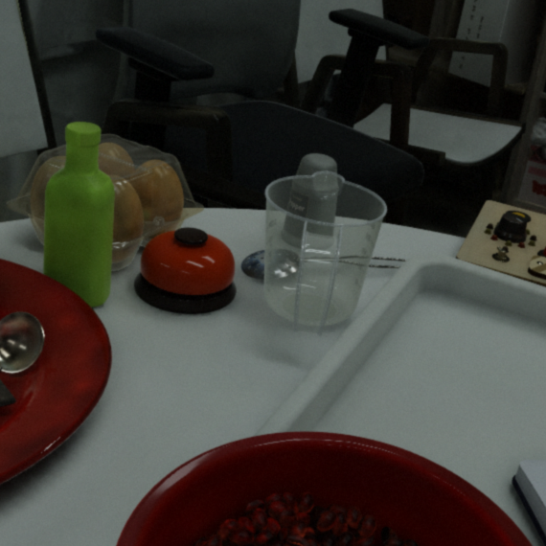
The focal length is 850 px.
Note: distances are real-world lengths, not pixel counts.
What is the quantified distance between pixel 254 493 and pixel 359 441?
0.170ft

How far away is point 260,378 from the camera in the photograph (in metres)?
0.53

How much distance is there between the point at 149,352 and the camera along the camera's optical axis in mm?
538

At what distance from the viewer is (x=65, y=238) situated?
55.4 cm

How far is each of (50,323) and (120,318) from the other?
5.7 cm

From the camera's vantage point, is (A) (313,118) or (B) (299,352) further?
(A) (313,118)

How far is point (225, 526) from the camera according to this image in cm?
36.0

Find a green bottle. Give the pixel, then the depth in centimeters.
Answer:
(76,249), 55.6 centimeters

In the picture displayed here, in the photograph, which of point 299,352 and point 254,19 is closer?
point 299,352

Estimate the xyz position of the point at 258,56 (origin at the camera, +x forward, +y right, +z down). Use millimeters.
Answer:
(1863, -32, -472)

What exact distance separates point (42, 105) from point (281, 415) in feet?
3.87

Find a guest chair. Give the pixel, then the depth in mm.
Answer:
(457, 154), 2074 mm

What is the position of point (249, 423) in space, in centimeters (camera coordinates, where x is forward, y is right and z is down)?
(48.5, -1.3, 8.5)

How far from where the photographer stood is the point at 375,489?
37.7 centimetres

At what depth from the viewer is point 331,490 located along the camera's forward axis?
0.38 metres

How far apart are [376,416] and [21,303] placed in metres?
0.23

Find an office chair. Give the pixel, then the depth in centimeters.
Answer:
[177, 34], 167.7 centimeters

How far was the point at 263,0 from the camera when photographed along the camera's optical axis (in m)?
1.80

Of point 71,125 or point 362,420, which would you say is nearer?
point 362,420

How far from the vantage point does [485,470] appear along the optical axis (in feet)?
1.52
